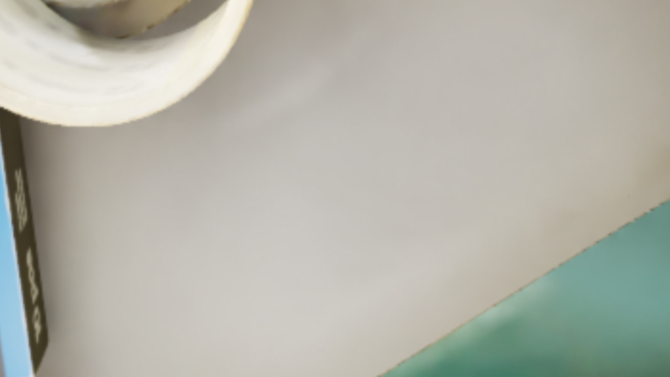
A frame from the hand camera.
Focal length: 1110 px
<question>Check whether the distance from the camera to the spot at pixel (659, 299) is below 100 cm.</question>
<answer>no</answer>
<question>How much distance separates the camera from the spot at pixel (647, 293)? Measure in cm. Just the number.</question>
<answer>129.6</answer>
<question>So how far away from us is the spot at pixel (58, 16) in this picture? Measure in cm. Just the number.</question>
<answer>32.8</answer>
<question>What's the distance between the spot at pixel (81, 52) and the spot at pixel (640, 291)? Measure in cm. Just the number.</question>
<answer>108.0</answer>
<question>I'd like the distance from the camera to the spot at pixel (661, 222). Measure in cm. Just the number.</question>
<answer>126.4</answer>
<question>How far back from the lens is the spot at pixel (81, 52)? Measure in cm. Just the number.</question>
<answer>31.0</answer>
